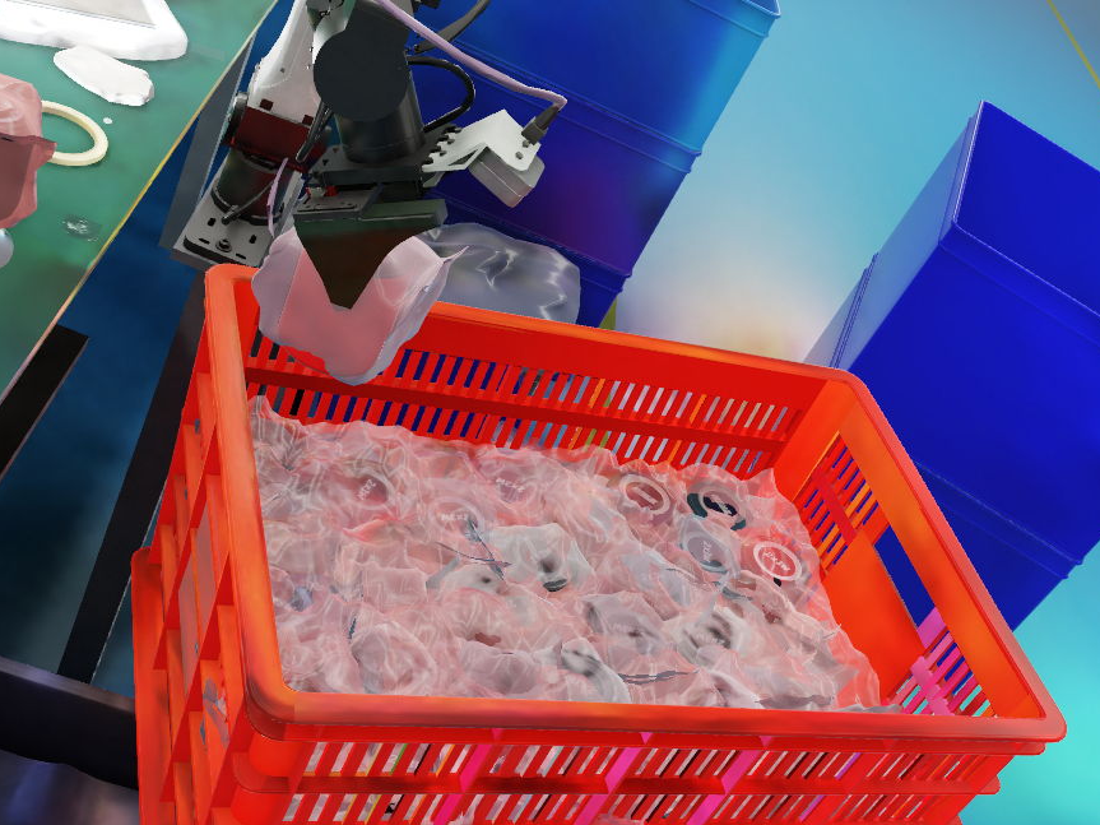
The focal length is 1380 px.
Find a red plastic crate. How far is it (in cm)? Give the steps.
Pixel: (403, 508)
Opposite edges: (131, 591), (987, 591)
Size in the image = 987 - 131 = 856 px
True size ≈ 81.0 cm
Distance from the camera = focal length * true size / size in the image = 1380 * 81.0 / 856 = 130.6 cm
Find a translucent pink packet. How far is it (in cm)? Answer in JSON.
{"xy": [409, 286], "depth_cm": 97.9}
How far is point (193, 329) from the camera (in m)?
1.420
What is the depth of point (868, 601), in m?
1.375
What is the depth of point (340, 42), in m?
0.816
